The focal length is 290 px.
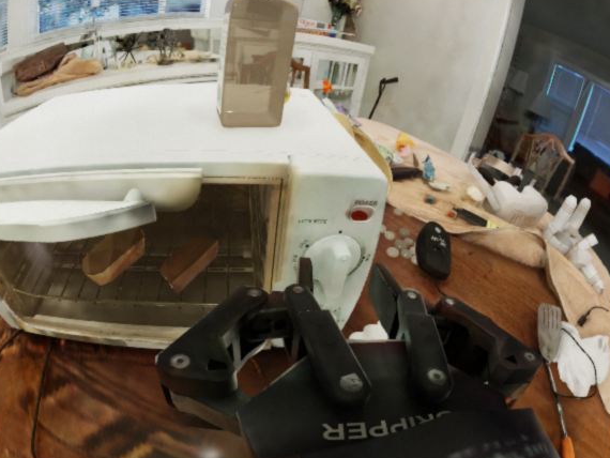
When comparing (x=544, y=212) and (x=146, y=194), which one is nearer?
(x=146, y=194)

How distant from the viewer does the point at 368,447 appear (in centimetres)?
3.8

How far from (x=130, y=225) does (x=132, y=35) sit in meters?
1.753

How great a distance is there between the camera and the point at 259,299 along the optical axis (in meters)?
0.111

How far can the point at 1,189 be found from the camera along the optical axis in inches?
3.99

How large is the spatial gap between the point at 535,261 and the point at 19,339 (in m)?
0.797

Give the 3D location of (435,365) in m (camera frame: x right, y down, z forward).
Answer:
(0.039, 0.041, 0.073)

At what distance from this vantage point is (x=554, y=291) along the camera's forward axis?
0.368 m

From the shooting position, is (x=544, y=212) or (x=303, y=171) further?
(x=544, y=212)

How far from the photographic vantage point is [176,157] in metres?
0.135

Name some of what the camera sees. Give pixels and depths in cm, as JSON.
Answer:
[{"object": "slotted spatula", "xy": [548, 345], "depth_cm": 27.5}, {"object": "spice jar", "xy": [255, 2], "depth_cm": 12.6}, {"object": "white crumpled cloth", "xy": [574, 359], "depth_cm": 25.3}, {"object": "chair", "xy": [552, 139], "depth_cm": 116.9}]

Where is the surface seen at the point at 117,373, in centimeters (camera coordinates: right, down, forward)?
(-18.3, 14.1, 21.2)

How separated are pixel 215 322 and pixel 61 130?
7.92 inches

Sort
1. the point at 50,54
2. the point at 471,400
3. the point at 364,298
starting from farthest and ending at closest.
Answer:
1. the point at 50,54
2. the point at 364,298
3. the point at 471,400

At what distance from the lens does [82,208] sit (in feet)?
0.354

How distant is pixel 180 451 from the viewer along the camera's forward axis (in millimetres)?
172

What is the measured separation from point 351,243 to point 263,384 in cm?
16.4

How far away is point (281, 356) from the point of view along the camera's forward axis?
265 millimetres
